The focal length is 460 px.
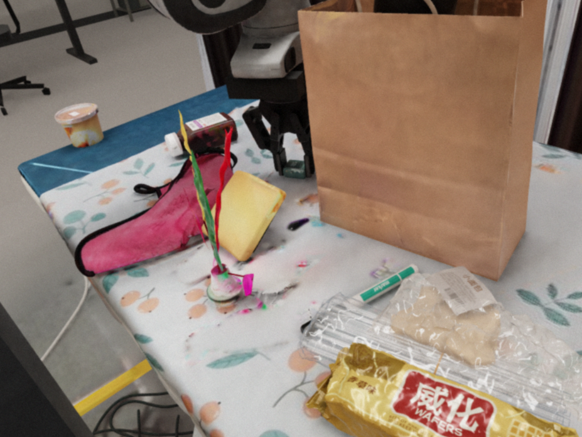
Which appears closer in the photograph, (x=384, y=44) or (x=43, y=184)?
(x=384, y=44)

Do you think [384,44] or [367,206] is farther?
[367,206]

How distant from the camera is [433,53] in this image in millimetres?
387

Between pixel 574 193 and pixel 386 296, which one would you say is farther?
pixel 574 193

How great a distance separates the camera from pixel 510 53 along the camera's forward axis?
0.351m

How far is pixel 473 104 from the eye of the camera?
39.1cm

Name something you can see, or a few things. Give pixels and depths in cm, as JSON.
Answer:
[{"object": "colourful ornament", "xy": [221, 285], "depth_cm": 48.8}, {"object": "bread", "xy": [452, 313], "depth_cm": 38.9}, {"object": "yellow sponge", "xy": [244, 194], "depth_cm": 54.9}, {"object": "paper bag", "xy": [434, 164], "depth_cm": 44.7}]

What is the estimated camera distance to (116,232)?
0.581 meters

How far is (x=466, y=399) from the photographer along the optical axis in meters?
0.330

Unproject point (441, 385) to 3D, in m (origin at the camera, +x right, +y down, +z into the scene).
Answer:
(0.111, 0.124, 0.341)

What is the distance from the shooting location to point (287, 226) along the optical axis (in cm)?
59.6

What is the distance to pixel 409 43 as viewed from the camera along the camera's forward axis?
0.395m

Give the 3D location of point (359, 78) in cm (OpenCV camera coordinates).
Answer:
(6.6, -13.4, 44.6)

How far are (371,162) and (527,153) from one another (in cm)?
15.9

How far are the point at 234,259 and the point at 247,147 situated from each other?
0.291 metres

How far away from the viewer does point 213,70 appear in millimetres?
1392

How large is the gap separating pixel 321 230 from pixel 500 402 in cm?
30.3

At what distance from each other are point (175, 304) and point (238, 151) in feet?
1.149
